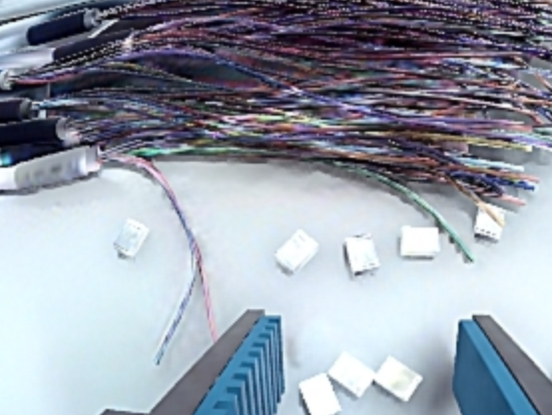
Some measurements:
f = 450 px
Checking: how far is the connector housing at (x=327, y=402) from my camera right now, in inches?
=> approx. 3.4 inches
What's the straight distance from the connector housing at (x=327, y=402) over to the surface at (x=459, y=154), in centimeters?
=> approx. 6.8 centimeters
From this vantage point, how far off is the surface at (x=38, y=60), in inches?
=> approx. 5.9 inches
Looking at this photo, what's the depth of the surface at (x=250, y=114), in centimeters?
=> approx. 12.0 centimeters
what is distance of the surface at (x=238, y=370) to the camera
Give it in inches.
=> approx. 2.4 inches
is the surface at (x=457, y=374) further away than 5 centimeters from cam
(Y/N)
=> Y
